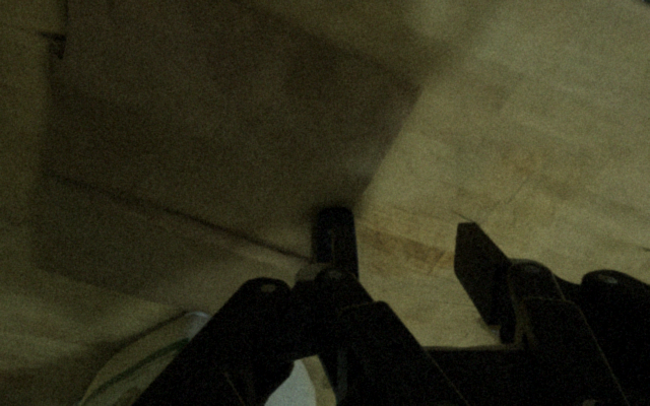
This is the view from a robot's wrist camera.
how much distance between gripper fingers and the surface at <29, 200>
0.219 metres
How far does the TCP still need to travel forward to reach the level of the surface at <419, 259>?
0.101 metres
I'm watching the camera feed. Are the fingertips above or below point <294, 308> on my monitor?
above
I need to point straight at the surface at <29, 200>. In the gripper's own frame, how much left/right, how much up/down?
0.199 metres left / 0.011 metres down
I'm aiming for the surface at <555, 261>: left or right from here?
right
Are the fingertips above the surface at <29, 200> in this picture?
no
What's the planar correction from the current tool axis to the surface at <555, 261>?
0.124 metres right / 0.060 metres down
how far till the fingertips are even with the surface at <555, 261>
0.101 metres
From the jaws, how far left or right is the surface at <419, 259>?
0.034 metres right
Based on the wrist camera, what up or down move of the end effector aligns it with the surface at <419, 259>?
0.058 metres down
